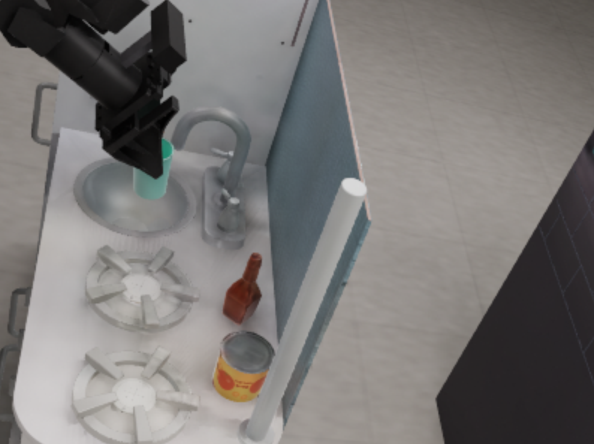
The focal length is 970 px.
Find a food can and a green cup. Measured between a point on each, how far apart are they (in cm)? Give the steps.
Food can: pixel (243, 372), depth ≈ 108.0 cm
Green cup: pixel (139, 181), depth ≈ 117.1 cm
Difference across the image ≈ 26.4 cm
Depth difference = 117.1 − 108.0 = 9.1 cm
Distance = √(difference across the image² + depth difference²) = √(26.4² + 9.1²) = 27.9 cm
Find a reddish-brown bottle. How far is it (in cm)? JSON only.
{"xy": [243, 304], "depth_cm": 117.4}
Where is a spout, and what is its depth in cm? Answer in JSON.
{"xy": [234, 180], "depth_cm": 129.6}
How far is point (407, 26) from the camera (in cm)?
297.2
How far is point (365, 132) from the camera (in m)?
2.492
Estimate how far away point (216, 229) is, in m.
1.288
